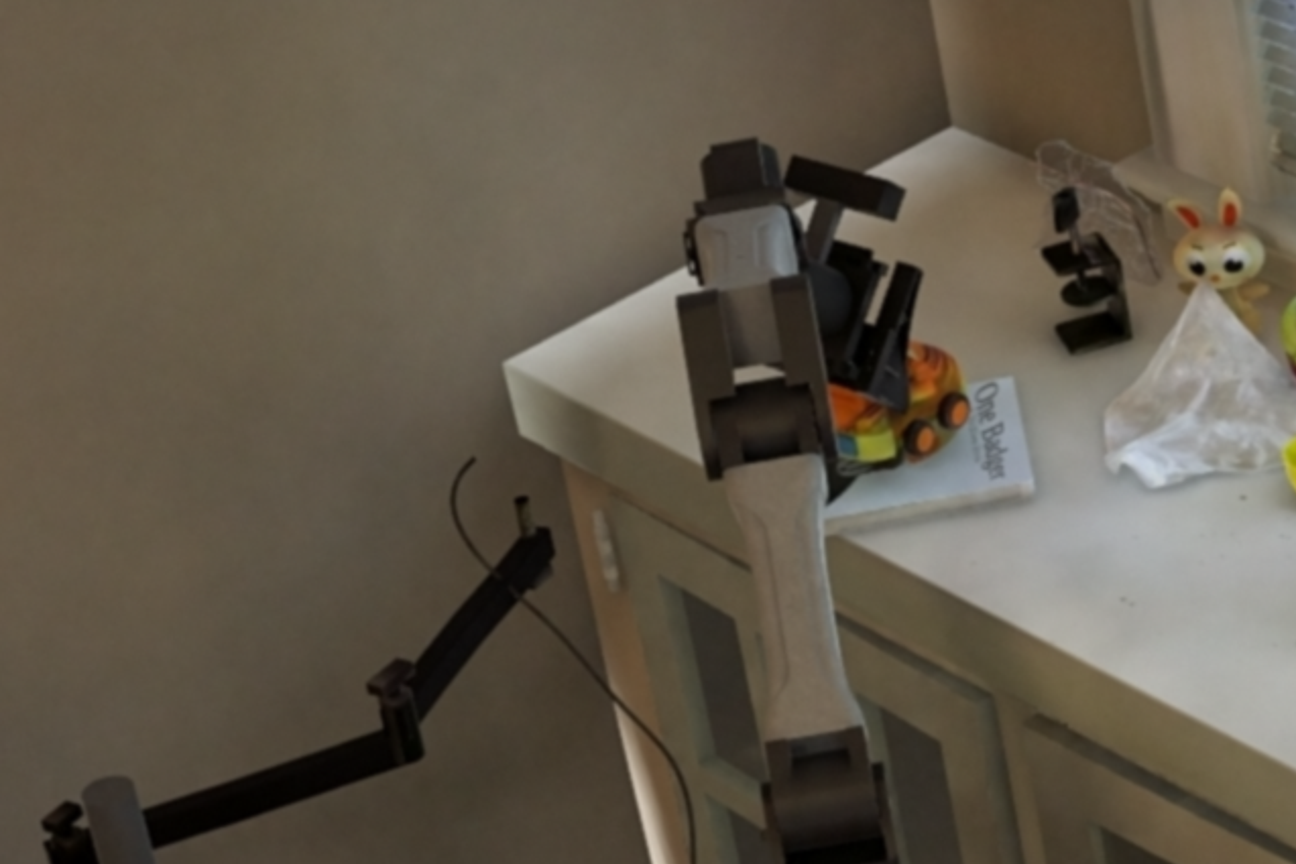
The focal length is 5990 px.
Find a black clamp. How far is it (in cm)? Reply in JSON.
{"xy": [1091, 332], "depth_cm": 459.8}
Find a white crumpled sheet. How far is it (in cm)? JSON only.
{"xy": [1205, 381], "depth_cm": 445.3}
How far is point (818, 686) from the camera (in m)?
3.917
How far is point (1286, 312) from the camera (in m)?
4.431
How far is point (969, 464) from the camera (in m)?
4.439
